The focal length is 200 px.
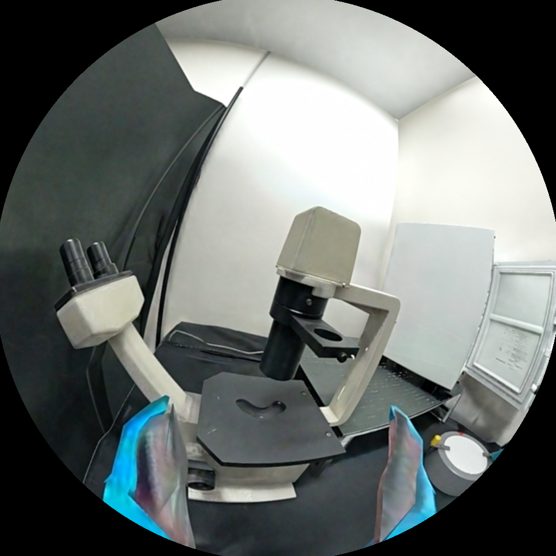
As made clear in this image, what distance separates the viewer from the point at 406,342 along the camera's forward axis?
45.8cm

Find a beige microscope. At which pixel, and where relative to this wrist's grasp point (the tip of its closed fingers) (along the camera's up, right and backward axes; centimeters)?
(245,455), offset (-11.4, -3.9, -5.5)

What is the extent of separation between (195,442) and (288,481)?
19.9cm

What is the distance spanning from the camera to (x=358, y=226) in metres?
0.185

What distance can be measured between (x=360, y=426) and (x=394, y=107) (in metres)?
1.976

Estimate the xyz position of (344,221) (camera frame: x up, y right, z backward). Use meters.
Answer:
(0.056, 0.066, -0.180)

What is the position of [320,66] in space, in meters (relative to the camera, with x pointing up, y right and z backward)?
(1.571, 0.317, -0.808)

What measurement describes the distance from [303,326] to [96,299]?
0.199 meters

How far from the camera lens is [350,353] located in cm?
13.7

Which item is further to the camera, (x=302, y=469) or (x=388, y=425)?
(x=388, y=425)

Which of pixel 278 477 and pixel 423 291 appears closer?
pixel 278 477

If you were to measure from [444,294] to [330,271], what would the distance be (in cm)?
44.9

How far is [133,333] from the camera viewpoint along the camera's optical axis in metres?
0.183

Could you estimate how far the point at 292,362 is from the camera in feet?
0.657

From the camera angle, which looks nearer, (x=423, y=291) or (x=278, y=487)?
(x=278, y=487)

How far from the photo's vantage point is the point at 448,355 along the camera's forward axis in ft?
1.104

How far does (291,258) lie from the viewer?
181 mm

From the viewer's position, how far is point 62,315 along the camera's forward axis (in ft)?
0.321
